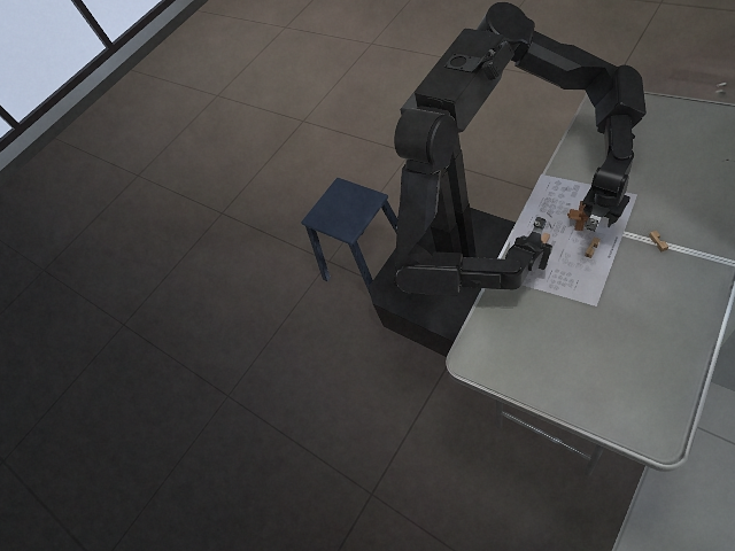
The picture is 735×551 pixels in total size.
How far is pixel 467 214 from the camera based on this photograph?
1.866 meters

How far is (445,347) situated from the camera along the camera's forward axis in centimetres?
205.7

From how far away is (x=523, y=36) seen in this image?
4.328 ft

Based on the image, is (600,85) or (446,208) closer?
(600,85)

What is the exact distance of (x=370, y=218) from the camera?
2115mm

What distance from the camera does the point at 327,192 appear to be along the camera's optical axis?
224.9cm

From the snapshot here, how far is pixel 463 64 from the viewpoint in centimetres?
125.3

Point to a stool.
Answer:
[349,215]

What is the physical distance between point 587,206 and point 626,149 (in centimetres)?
17.8

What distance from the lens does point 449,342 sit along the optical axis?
1.984m

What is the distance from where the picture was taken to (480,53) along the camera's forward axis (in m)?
1.261

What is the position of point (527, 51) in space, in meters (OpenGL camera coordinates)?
(0.419, 0.587, -1.346)

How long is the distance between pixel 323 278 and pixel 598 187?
4.880 ft

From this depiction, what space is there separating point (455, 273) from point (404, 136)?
36.9 centimetres

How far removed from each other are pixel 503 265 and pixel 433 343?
0.842m

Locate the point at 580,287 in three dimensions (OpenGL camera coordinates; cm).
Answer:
(59.5, -3.4, -143.4)

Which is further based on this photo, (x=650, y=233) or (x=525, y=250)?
(x=650, y=233)

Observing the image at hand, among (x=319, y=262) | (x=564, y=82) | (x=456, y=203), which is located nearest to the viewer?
(x=564, y=82)
